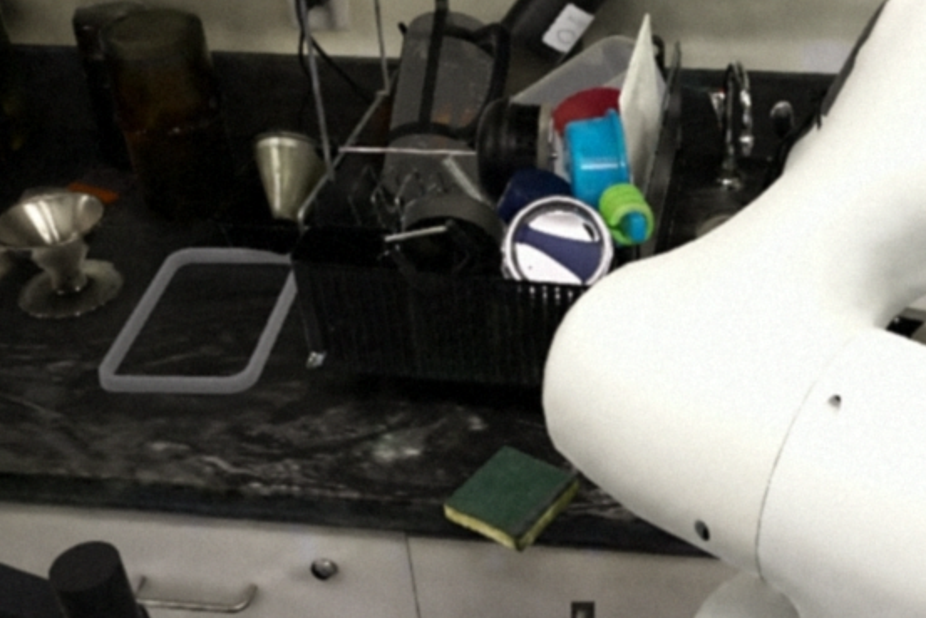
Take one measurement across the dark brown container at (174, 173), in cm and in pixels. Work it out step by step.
Real span ≈ 10.2 cm
Opposite edges: (137, 182), (234, 160)
Apparent span = √((234 - 137)² + (182 - 160)²) = 99 px
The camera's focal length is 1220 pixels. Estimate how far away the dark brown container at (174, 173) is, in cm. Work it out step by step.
Distance = focal length · real span / apparent span = 1220 · 10.2 / 99 = 125.7 cm
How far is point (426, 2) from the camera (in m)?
1.379
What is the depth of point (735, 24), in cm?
135.6
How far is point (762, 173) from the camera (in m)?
1.404
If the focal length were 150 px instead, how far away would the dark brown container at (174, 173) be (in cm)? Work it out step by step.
Distance = focal length · real span / apparent span = 150 · 10.2 / 99 = 15.5 cm
